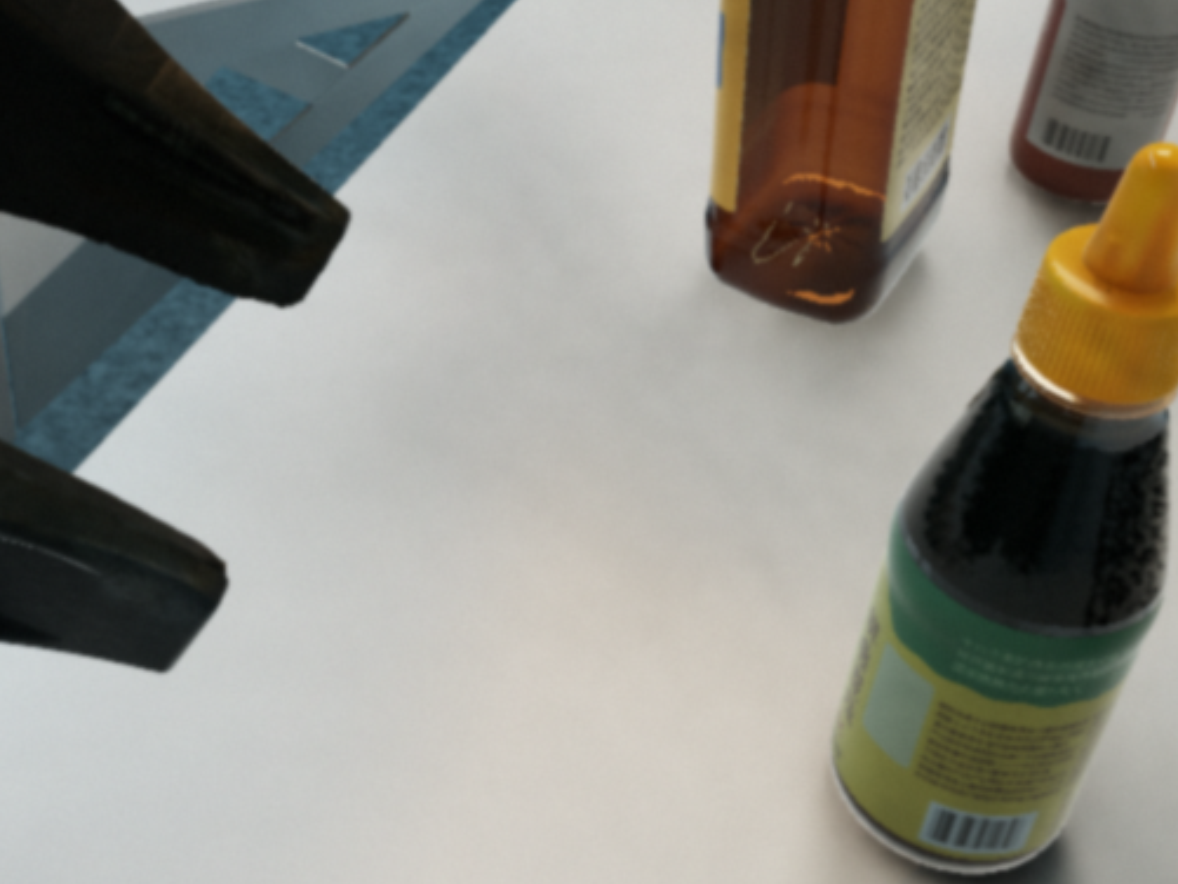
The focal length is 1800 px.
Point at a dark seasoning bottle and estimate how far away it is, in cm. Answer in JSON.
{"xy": [1040, 492], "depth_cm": 34.5}
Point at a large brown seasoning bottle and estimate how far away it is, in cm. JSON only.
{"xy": [864, 109], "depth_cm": 49.9}
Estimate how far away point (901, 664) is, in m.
0.382
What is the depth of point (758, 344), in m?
0.557
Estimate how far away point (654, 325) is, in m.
0.562
